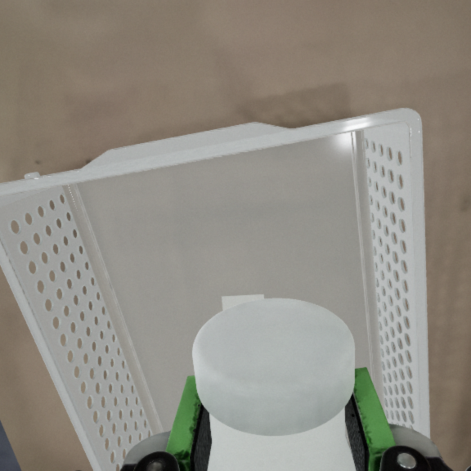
The approach-axis offset between the TCP and the white plastic basket at (181, 257) is 134 millimetres.
To center the white plastic basket at (181, 257) on the tool axis, the gripper moves 62 millimetres to the left and 7 millimetres up.
